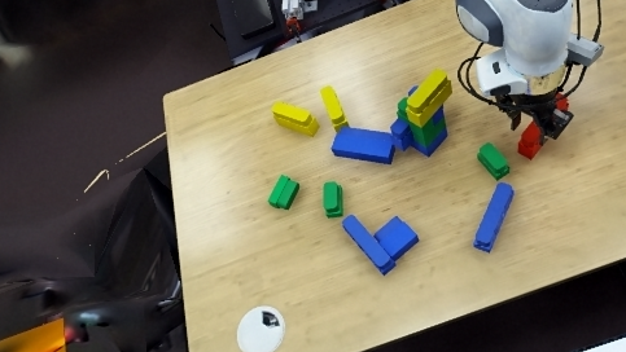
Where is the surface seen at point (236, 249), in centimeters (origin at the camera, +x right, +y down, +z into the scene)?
(-15.0, 14.9, 110.1)

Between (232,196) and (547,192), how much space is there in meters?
0.647

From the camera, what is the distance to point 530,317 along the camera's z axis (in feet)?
5.073

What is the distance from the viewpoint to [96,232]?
2.226 m

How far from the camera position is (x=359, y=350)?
0.926 meters

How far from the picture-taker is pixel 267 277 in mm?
1049

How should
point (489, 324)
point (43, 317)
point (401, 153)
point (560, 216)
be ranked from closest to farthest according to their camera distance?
point (560, 216)
point (401, 153)
point (489, 324)
point (43, 317)

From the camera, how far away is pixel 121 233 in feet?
7.168

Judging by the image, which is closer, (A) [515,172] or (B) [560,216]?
(B) [560,216]

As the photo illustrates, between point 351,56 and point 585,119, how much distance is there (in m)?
0.542

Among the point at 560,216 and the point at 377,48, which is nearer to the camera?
the point at 560,216

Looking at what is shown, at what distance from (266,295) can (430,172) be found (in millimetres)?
402

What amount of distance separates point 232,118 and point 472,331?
96.9cm

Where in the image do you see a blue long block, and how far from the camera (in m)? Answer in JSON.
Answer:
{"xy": [376, 145], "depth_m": 1.074}

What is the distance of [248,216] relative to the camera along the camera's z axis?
44.43 inches

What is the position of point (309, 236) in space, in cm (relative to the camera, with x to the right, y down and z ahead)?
(-0.4, 12.0, 106.2)

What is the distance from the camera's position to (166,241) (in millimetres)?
2100

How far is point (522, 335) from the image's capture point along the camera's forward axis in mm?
1531

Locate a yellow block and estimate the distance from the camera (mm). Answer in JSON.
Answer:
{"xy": [287, 115], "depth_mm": 1147}
